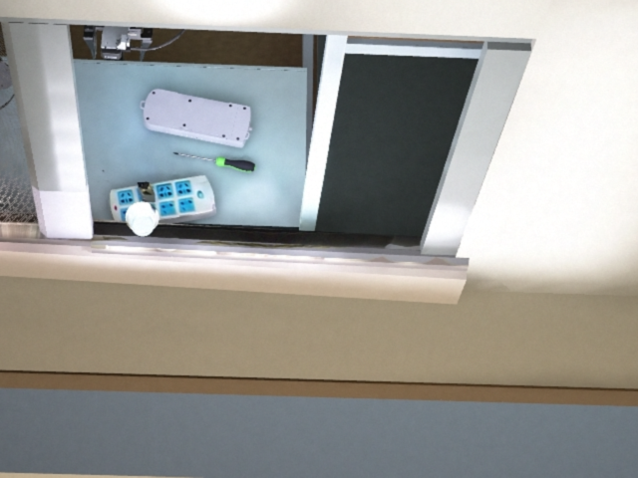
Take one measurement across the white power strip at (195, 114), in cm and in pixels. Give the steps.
Real size ≈ 9.7 cm
Edges: (191, 138), (199, 97)
Size in pixels = √((199 - 191)² + (138 - 97)²) = 42 px
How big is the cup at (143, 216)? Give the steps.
Real size ≈ 7.0 cm
Edges: (131, 229), (154, 206)
Size in pixels = √((154 - 131)² + (229 - 206)²) = 33 px
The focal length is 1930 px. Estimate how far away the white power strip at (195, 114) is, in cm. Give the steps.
Distance = focal length × real size / size in pixels = 1930 × 9.7 / 42 = 445.7 cm
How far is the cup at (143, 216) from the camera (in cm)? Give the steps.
Distance = focal length × real size / size in pixels = 1930 × 7.0 / 33 = 409.4 cm
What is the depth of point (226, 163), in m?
4.394
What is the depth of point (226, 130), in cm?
440.4
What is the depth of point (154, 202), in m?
4.330
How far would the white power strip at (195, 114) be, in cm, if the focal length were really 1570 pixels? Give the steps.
Distance = focal length × real size / size in pixels = 1570 × 9.7 / 42 = 362.6 cm
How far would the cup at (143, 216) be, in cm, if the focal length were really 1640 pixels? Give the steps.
Distance = focal length × real size / size in pixels = 1640 × 7.0 / 33 = 347.9 cm
